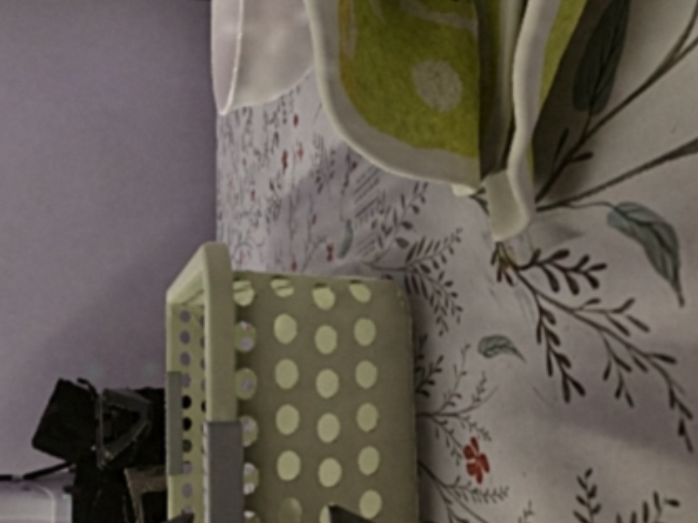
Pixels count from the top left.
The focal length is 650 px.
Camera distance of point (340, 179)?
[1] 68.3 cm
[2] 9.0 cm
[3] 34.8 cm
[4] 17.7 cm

3

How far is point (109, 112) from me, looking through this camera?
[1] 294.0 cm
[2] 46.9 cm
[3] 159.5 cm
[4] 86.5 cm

4

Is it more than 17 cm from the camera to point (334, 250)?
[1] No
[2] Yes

2

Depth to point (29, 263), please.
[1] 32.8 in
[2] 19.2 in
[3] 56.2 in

1

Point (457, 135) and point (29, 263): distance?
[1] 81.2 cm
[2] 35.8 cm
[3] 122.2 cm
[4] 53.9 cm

1

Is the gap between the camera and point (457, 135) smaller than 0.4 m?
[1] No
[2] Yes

2

